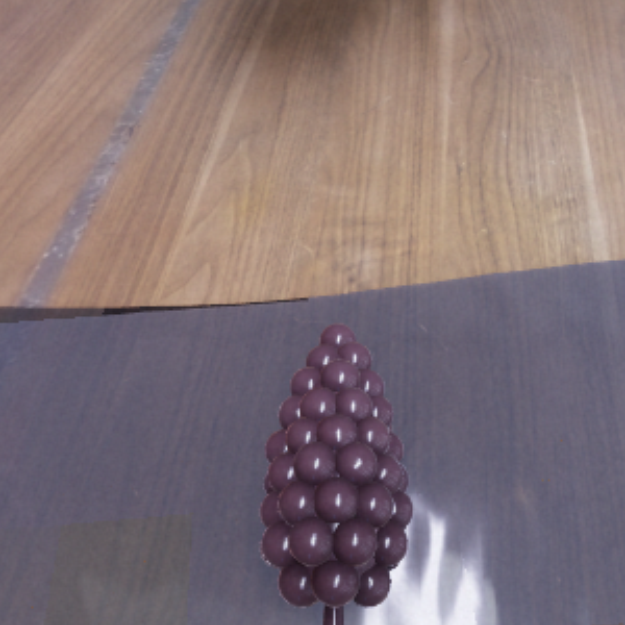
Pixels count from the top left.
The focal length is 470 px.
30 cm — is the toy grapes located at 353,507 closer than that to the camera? yes
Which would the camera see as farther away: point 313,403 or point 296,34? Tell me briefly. Of point 313,403 and point 296,34, the one farther from the camera is point 296,34.
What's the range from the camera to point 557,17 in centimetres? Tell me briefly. The camera is separated from point 557,17 by 49.9 cm.
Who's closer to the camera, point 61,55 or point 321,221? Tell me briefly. Of point 61,55 and point 321,221, nearest the camera position is point 321,221.
